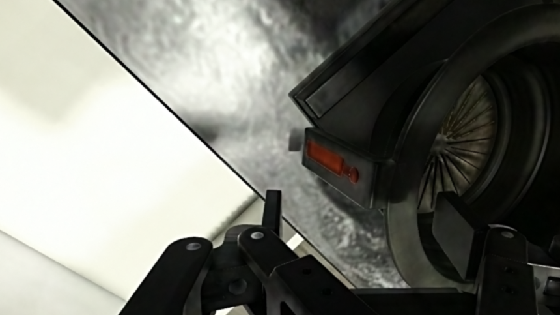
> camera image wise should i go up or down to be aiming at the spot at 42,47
Up
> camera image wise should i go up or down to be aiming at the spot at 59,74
Up
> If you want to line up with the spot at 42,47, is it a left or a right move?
Left
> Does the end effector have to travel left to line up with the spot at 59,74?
Yes
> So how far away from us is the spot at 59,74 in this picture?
Approx. 0.345 m
